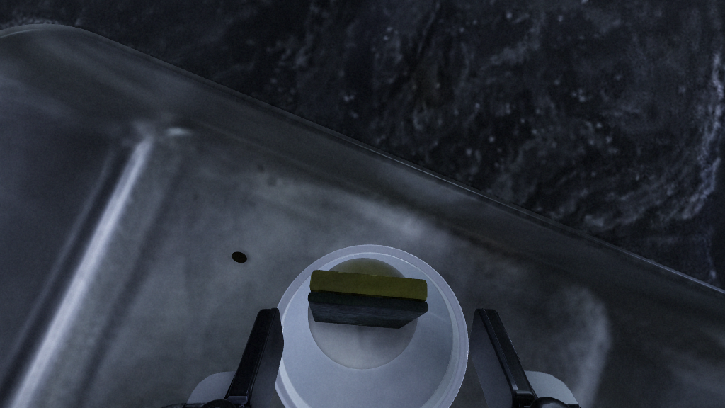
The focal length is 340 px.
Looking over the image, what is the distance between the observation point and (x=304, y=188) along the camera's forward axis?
0.868 feet

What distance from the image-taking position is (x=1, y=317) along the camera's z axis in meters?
0.20

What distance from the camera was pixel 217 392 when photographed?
0.324ft

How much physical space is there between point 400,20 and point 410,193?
0.09 m

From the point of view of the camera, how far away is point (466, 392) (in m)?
0.27

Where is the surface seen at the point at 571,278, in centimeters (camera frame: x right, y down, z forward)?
(16.1, 5.8, 26.0)

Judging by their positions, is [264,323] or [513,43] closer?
[264,323]

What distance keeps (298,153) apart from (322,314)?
0.11 m

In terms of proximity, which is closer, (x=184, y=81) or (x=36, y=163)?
(x=184, y=81)

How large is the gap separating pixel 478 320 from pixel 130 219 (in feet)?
0.84

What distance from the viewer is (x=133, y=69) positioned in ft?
0.53

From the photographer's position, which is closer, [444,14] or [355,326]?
[444,14]

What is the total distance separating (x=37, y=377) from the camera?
0.782 feet

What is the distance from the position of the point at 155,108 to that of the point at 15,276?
0.416 ft

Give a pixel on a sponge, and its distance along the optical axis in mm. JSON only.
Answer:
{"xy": [336, 298], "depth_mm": 189}

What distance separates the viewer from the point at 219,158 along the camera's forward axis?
26.4 centimetres

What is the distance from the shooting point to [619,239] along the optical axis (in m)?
0.14

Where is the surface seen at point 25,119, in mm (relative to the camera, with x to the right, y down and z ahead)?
(-168, -42, 168)
